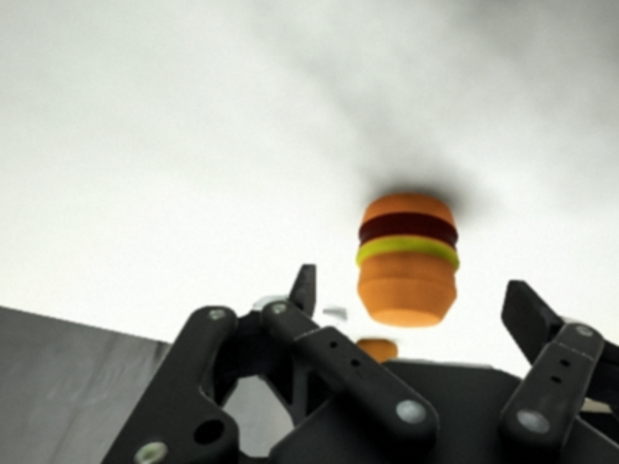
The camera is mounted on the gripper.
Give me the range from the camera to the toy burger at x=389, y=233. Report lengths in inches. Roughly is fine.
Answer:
6 in
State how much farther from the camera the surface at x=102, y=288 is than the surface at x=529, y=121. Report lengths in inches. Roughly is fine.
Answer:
13 in
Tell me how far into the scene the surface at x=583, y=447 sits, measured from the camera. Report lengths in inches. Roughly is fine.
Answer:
3 in
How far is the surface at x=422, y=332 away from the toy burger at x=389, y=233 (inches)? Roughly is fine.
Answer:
13 in
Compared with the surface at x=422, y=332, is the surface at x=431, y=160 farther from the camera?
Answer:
nope
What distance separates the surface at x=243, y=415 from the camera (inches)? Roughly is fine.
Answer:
67 in
